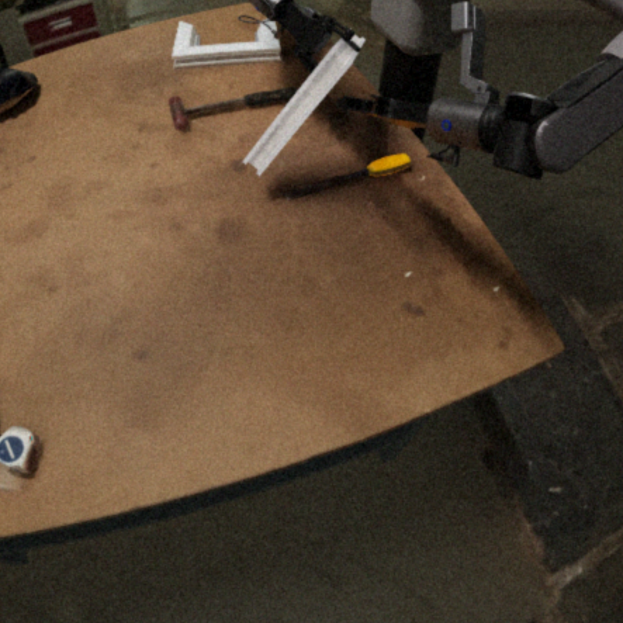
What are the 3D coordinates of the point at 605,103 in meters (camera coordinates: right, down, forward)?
(0.317, -0.210, 0.433)

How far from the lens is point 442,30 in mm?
849

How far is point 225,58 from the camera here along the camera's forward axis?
1033 millimetres

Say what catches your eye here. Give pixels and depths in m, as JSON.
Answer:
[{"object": "dark cloth", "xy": [10, 85], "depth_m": 0.905}, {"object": "yellow handled chisel", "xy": [391, 162], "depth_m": 0.850}, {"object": "mallet", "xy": [255, 100], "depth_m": 0.939}]

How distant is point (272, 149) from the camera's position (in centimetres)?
74.6

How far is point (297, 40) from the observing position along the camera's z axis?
73.9 centimetres

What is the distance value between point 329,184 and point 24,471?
0.657 meters

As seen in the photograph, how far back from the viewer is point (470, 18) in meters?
0.501

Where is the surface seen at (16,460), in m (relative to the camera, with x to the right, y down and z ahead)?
(-0.373, 0.199, 0.543)

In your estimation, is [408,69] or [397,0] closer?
[397,0]

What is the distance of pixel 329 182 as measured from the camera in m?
0.840

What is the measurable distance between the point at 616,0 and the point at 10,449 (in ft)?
3.283

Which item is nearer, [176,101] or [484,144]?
[484,144]

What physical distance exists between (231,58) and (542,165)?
2.744ft

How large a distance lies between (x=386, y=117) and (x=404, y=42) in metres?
0.394

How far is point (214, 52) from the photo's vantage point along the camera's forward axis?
1.010 m

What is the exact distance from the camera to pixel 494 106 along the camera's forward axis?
0.496m

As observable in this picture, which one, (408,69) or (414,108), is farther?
(408,69)
